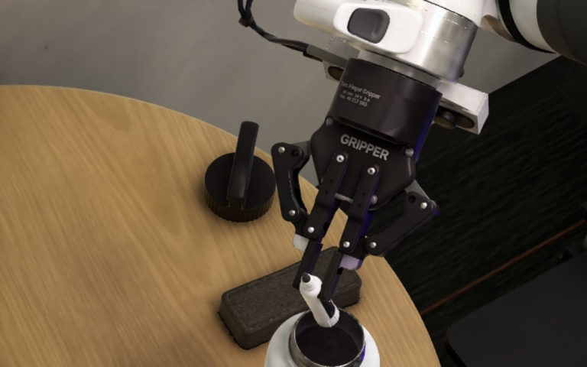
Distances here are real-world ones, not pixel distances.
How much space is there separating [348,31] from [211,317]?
49.1 cm

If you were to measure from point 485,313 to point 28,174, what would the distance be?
451 millimetres

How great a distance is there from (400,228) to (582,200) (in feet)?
4.601

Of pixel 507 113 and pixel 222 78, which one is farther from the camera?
pixel 507 113

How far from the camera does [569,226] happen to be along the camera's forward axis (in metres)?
2.826

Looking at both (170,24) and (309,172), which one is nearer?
(170,24)

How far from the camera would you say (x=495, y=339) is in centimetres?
187.5

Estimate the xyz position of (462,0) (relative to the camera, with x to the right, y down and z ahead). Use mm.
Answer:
(123, -132, 1477)

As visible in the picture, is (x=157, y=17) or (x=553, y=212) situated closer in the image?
(x=157, y=17)

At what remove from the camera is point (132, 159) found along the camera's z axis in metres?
1.962

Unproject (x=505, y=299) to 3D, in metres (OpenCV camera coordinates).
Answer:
(0.198, 0.108, 1.901)

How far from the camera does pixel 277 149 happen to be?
1516 mm

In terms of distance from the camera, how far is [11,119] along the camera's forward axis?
1.974 metres

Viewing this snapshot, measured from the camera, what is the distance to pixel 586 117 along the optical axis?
9.654 feet

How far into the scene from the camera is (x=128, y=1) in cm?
214.6

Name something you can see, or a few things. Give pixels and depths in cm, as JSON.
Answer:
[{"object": "dry erase marker", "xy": [310, 284], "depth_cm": 148.8}, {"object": "black lid", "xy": [234, 192], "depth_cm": 187.9}]

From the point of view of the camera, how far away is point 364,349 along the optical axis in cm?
160.3

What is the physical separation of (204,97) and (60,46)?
31.5 cm
